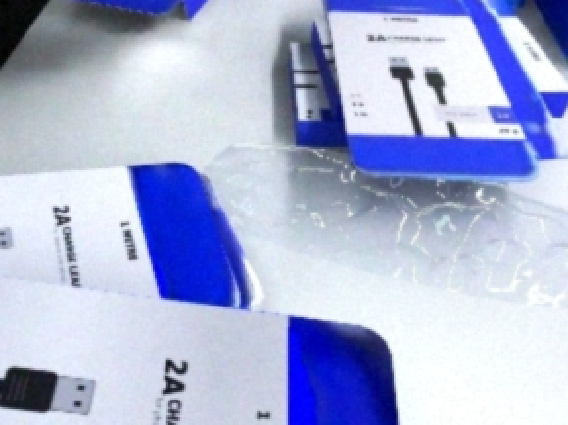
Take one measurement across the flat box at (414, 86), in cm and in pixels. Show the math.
True span ≈ 12.3 cm
Edge pixels: (339, 86), (534, 86)
Span in the image = 534 - 339 = 195 px
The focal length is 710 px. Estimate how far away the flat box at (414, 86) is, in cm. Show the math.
Depth = focal length * true span / span in the image = 710 * 12.3 / 195 = 44.8 cm
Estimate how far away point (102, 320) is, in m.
0.240
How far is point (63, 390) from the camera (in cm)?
22.2
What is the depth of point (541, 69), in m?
0.470
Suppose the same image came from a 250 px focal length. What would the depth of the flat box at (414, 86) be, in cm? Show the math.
Depth = focal length * true span / span in the image = 250 * 12.3 / 195 = 15.8 cm
